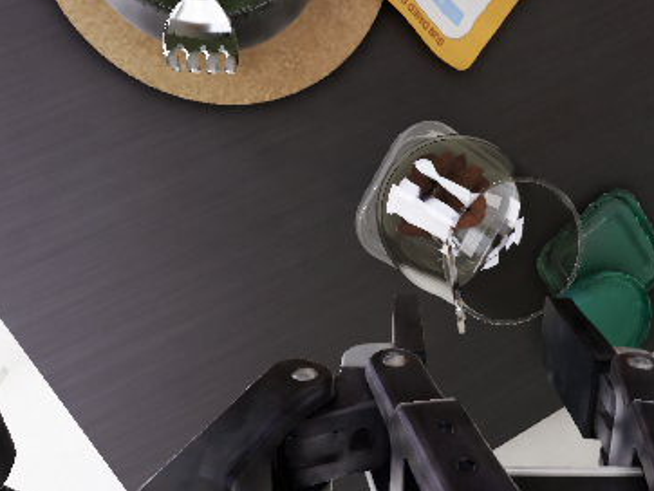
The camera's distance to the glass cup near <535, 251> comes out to 30.3 cm.
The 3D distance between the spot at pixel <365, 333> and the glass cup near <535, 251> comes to 13.4 cm.
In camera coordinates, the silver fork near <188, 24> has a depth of 19.8 cm.
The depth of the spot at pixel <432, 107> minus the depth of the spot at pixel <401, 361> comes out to 22.9 cm.
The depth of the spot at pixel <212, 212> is 34.9 cm.
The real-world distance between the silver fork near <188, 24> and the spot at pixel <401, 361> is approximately 14.1 cm.
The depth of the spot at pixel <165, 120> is 32.9 cm.
